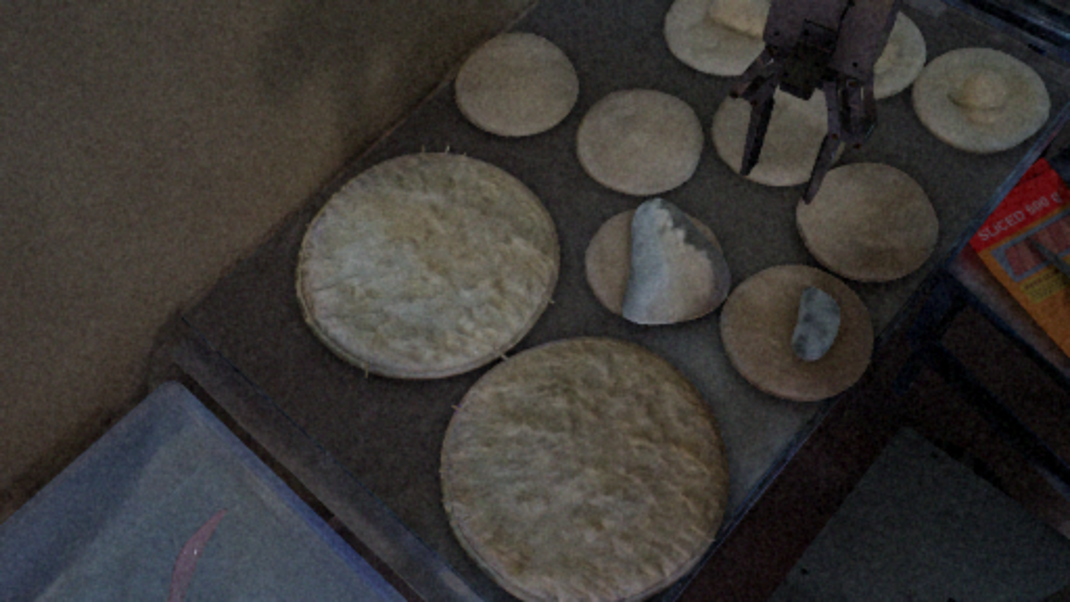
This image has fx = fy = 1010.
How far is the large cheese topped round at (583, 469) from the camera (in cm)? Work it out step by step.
True size ≈ 28.6 cm
Edge pixels: (441, 469), (729, 469)
Size in pixels = 729 - 441 = 288 px
Depth = focal length × true size / size in pixels = 1010 × 28.6 / 288 = 100.3 cm
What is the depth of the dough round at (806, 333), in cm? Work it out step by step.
True size ≈ 15.7 cm
Edge pixels: (721, 333), (873, 333)
Size in pixels = 873 - 721 = 152 px
Depth = focal length × true size / size in pixels = 1010 × 15.7 / 152 = 104.3 cm
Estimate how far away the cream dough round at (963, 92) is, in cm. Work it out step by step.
True size ≈ 14.9 cm
Edge pixels: (920, 71), (1038, 129)
Size in pixels = √((1038 - 920)² + (129 - 71)²) = 131 px
Depth = focal length × true size / size in pixels = 1010 × 14.9 / 131 = 114.9 cm
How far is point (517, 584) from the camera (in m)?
0.948
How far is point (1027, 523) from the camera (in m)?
1.413
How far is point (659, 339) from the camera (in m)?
1.079
